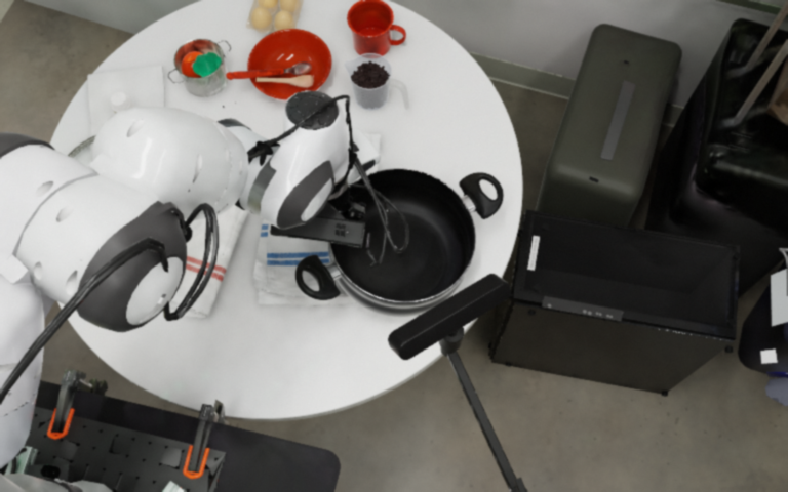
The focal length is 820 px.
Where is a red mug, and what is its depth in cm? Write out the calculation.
Position in the image: (371, 32)
Edge pixels: (356, 2), (387, 52)
Span in pixels = sqrt((387 - 356)**2 + (52 - 2)**2) = 59 px
Actual span ~ 11.2 cm
Depth = focal length * actual span / span in pixels = 820 * 11.2 / 59 = 155.7 cm
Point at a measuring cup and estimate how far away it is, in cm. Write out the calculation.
Position in the image: (371, 98)
Edge pixels: (368, 53), (384, 105)
Span in pixels = sqrt((384 - 368)**2 + (105 - 53)**2) = 54 px
Actual span ~ 10.2 cm
Depth = focal length * actual span / span in pixels = 820 * 10.2 / 54 = 154.9 cm
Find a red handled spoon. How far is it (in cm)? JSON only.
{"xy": [303, 66], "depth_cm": 161.5}
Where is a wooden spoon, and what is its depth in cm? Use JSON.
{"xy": [307, 80], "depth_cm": 159.4}
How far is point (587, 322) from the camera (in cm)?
168.7
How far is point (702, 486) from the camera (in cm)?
196.2
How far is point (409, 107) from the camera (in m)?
1.581
